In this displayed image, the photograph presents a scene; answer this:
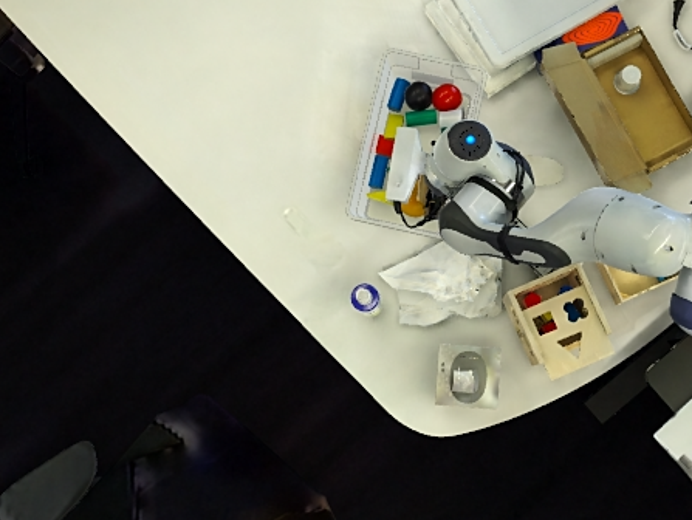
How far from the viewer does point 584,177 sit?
1848mm

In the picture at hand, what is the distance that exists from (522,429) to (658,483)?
14.92 inches

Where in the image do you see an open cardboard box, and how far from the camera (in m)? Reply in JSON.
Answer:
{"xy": [612, 116], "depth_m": 1.805}

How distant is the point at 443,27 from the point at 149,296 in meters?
1.208

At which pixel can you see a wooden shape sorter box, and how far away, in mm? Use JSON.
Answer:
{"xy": [573, 338], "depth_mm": 1803}

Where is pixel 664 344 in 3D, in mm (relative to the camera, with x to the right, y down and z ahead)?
(819, 216, 2438)

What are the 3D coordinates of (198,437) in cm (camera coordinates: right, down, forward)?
(-31.2, 37.7, 205.8)

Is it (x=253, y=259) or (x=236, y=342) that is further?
(x=236, y=342)

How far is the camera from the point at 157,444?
206.1 centimetres

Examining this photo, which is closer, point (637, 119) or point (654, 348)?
point (637, 119)

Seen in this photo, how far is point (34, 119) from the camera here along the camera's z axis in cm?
277.1

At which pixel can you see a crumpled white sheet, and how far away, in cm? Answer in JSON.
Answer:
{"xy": [460, 285], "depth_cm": 178.3}

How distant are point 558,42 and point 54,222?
5.035 ft

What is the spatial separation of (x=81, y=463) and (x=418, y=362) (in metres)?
0.688

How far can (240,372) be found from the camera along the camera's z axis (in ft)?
8.600

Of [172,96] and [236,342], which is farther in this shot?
[236,342]

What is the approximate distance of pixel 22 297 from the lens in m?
2.707

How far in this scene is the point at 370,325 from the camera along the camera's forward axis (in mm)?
1852

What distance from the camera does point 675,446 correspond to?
63.64 inches

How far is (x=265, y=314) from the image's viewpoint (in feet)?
8.645
